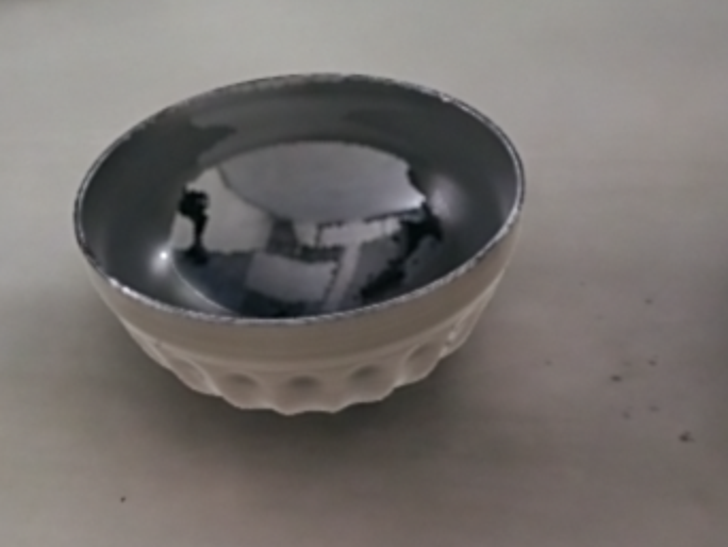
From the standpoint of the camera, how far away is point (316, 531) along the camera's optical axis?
0.806ft

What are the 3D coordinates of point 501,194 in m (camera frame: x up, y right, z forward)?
(0.025, 0.043, 0.275)

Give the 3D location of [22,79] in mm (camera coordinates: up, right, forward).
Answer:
(112, -198, 479)

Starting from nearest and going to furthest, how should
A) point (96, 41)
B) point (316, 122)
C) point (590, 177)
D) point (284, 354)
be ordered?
point (284, 354) → point (316, 122) → point (590, 177) → point (96, 41)

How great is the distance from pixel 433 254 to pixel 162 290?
9.5 centimetres

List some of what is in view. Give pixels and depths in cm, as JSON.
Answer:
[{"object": "steel bowl", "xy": [343, 260], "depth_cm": 32.0}]

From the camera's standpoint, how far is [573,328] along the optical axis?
30.3 cm

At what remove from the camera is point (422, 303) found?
21.9 centimetres

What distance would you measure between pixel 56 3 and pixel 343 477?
446 mm

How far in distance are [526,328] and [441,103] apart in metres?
0.083

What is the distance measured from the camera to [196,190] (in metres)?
0.317

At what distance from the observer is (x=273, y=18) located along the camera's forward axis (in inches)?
20.70

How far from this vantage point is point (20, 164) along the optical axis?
406 millimetres

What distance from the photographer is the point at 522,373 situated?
0.945 ft

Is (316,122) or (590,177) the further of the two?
(590,177)

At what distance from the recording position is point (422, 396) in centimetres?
28.2

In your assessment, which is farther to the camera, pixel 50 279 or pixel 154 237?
pixel 50 279

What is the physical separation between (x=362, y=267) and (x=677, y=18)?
0.933ft
